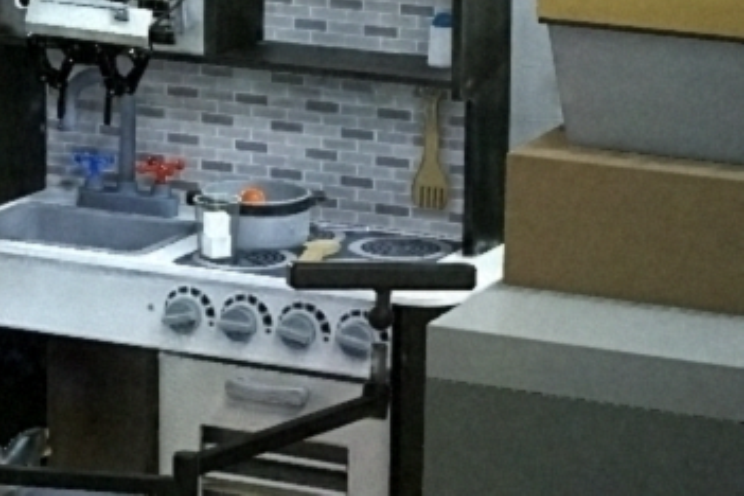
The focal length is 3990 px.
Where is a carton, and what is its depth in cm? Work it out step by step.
Position in the image: (600, 227)
Opposite edges: (616, 298), (635, 152)
Span in pixels = √((635 - 616)² + (298 - 152)²) = 147 px
True span ≈ 12.8 cm
Distance = focal length × true span / span in pixels = 3990 × 12.8 / 147 = 347.4 cm
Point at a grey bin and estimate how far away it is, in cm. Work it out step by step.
Position in the image: (600, 102)
Opposite edges: (635, 152), (647, 27)
Span in pixels = √((647 - 635)² + (152 - 27)²) = 126 px
True span ≈ 11.3 cm
Distance = focal length × true span / span in pixels = 3990 × 11.3 / 126 = 357.8 cm
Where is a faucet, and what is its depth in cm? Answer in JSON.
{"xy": [130, 160], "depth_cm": 468.9}
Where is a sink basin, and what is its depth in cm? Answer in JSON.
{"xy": [96, 236], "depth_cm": 469.4}
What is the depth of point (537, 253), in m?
3.503
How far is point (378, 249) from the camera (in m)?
4.516
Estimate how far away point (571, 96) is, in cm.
351.2
